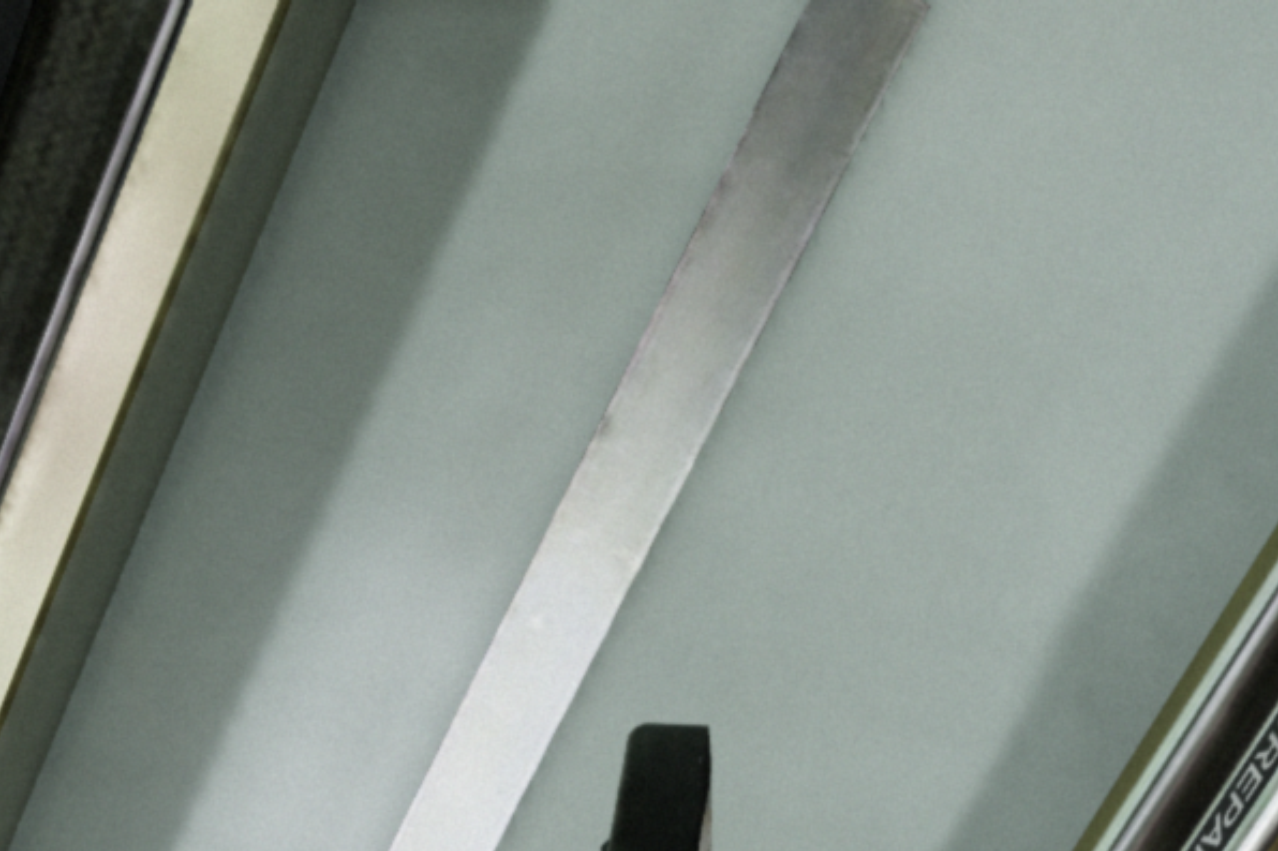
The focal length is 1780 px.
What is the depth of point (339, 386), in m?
0.435
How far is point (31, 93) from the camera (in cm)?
108.8
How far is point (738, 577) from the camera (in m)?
0.456
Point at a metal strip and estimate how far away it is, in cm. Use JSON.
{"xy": [826, 39], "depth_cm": 40.9}
